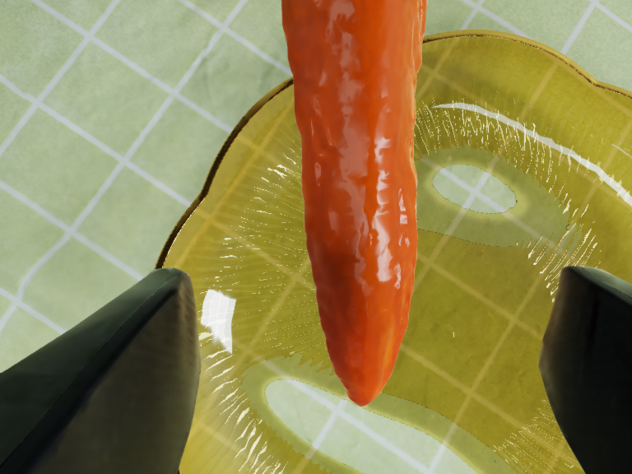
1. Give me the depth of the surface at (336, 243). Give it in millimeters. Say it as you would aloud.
one hundred sixteen millimetres
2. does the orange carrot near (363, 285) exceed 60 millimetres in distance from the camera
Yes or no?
yes
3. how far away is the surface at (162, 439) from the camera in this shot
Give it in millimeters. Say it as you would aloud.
seventy millimetres
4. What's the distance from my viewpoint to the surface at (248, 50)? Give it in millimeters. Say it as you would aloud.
two hundred forty-one millimetres
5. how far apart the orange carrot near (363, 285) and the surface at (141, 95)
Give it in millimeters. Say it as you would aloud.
one hundred seventy millimetres
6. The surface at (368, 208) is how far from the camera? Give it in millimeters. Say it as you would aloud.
one hundred thirteen millimetres
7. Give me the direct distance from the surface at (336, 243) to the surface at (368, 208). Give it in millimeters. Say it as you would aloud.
eleven millimetres
